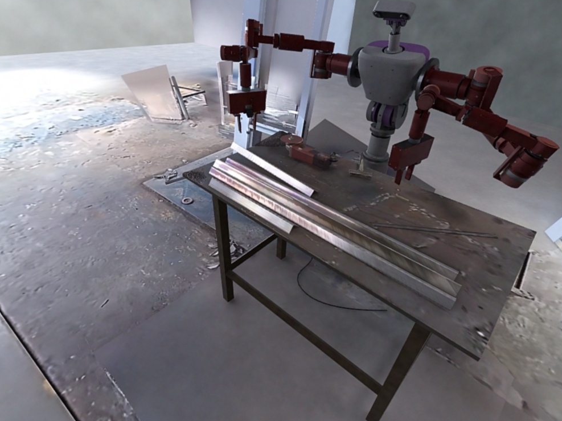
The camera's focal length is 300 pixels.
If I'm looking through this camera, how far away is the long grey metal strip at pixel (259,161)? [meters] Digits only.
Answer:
1.37
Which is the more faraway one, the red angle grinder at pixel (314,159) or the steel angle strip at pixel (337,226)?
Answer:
red angle grinder
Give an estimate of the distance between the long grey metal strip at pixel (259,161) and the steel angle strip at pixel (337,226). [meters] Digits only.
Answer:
0.55
